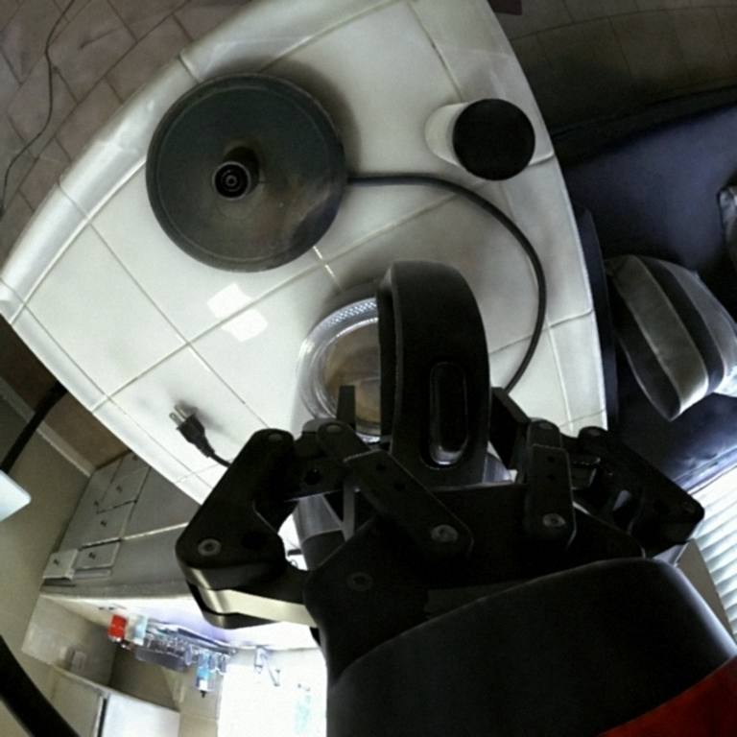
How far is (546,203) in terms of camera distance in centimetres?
26.1

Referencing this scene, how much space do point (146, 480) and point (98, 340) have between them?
140.4cm

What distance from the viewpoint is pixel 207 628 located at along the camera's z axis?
4.016ft

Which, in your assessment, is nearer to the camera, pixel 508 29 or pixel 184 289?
pixel 184 289

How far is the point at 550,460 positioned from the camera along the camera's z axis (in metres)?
0.099

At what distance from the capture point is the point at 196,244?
26.0 centimetres

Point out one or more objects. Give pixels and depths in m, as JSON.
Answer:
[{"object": "black power cord", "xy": [382, 179], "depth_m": 0.250}]

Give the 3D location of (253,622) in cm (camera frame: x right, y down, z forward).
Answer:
(-2.8, 6.1, 7.5)

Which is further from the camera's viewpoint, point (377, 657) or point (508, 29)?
point (508, 29)

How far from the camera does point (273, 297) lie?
0.314 metres

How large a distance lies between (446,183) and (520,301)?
129mm

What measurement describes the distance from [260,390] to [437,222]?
234 mm

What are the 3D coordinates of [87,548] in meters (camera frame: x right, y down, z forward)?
(-1.286, 0.824, 1.275)

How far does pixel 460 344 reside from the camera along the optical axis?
13.9cm

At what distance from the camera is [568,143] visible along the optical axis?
2.378 feet

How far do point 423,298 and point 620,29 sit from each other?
57.53 inches

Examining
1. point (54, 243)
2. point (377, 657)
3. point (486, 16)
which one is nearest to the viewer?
point (377, 657)

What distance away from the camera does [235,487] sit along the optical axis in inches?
3.54
